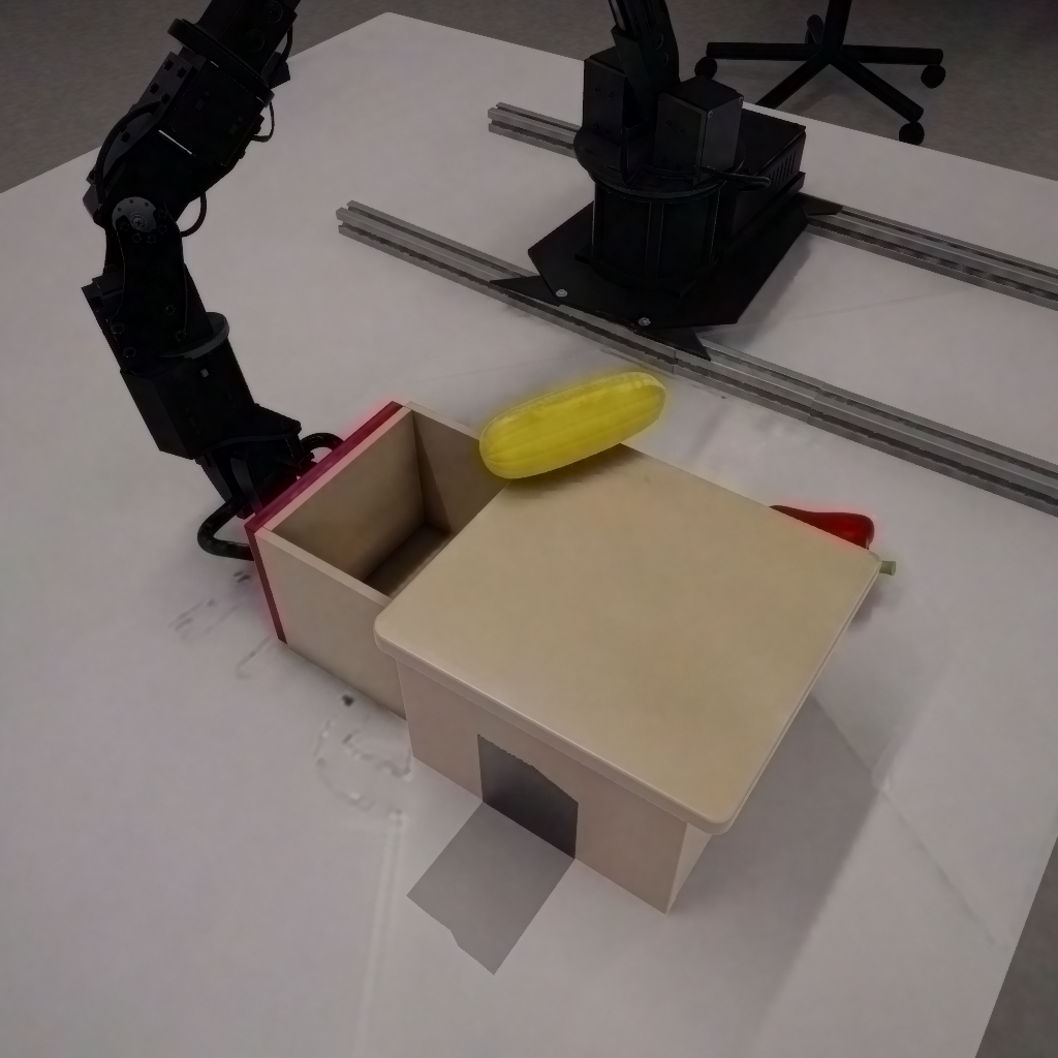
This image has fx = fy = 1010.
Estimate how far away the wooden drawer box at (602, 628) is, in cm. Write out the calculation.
Actual span ≈ 15.6 cm
Opposite edges: (455, 536), (781, 740)
Apparent span = √((781 − 455)² + (740 − 536)²) = 385 px
Depth = focal length × actual span ÷ apparent span = 1010 × 15.6 ÷ 385 = 40.9 cm
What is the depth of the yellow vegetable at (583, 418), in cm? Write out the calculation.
Actual span ≈ 9.2 cm
Opposite edges: (482, 457), (666, 388)
Apparent span = √((666 − 482)² + (457 − 388)²) = 197 px
Depth = focal length × actual span ÷ apparent span = 1010 × 9.2 ÷ 197 = 47.2 cm
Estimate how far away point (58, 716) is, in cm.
49.1
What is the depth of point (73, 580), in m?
0.551
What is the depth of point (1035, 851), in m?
0.440
